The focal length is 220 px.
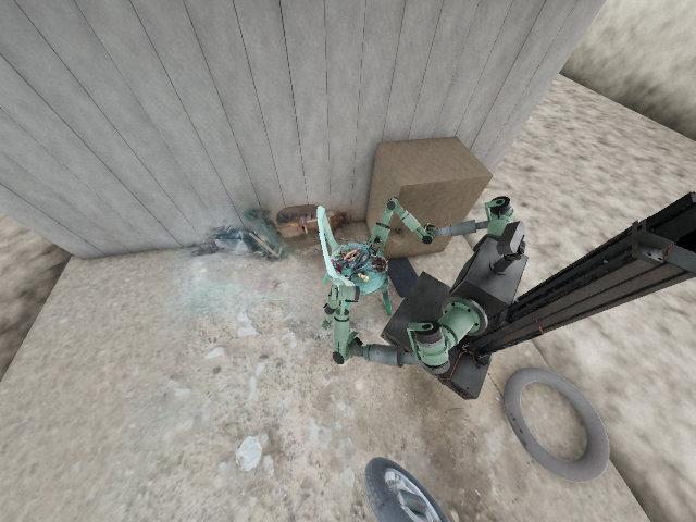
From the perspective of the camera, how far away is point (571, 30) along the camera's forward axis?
1.329 m

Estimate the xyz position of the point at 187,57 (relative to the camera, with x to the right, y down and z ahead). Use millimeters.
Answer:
(-775, -985, 1072)

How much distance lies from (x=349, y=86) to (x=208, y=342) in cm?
194.6

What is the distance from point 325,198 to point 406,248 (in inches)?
32.95

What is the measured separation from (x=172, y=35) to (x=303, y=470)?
89.21 inches

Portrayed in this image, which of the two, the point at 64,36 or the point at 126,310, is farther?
the point at 126,310

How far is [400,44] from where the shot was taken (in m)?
1.206

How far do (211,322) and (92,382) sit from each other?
73.0cm

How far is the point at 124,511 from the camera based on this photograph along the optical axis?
1127mm

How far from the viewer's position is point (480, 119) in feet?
5.470

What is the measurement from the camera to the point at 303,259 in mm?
2026

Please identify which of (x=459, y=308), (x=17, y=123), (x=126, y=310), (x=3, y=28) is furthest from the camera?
(x=126, y=310)

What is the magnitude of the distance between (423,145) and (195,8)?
1.411 meters

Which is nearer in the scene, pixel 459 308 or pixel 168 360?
pixel 459 308

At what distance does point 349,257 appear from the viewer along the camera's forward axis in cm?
153.2

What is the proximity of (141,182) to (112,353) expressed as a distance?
1.199m

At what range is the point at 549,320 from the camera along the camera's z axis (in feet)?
2.723

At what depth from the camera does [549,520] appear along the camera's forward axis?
3.834ft

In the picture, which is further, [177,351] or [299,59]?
[177,351]

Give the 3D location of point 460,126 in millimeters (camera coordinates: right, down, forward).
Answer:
(854, -1019, 1683)

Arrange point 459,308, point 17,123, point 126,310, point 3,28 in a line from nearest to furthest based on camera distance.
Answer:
point 459,308
point 3,28
point 17,123
point 126,310

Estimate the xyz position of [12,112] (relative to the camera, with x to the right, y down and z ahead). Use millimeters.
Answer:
(-1657, -733, 1096)

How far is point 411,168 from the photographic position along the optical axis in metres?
1.465
